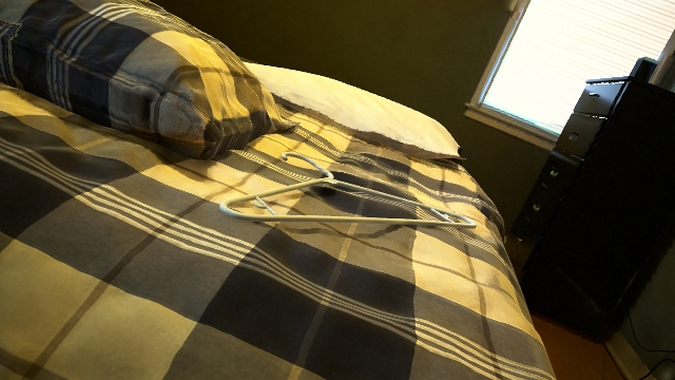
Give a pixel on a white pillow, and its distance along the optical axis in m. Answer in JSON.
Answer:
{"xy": [341, 113], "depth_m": 1.194}

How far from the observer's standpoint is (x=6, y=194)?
0.376 metres

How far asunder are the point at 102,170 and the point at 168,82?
0.496 feet

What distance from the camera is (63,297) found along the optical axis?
33.6 cm

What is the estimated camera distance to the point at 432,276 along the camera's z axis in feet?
1.675

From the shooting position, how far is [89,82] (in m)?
0.581

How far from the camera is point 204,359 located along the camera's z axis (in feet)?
1.068

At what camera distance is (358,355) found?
0.358 metres

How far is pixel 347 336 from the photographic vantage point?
0.365 metres

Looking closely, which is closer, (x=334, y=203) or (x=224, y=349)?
(x=224, y=349)

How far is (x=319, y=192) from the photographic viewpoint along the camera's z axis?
2.213 ft

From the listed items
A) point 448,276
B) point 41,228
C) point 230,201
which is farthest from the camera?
point 448,276

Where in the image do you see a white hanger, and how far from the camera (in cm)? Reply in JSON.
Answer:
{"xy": [236, 215], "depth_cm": 46.4}

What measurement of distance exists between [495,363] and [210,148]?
0.397 m

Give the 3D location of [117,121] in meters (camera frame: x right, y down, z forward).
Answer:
(-0.273, -0.084, 0.594)

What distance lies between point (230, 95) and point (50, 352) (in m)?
0.476

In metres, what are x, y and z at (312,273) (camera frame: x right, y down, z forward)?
(-0.023, 0.077, 0.439)

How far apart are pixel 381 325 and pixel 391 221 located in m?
0.232

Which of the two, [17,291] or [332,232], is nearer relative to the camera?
[17,291]
